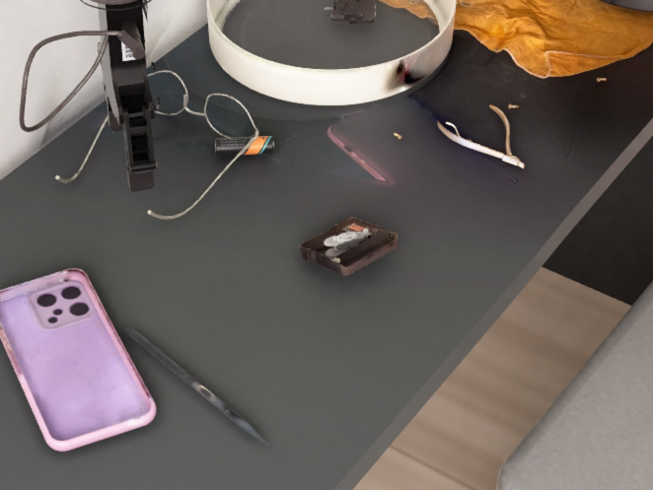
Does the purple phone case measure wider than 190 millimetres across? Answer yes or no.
no
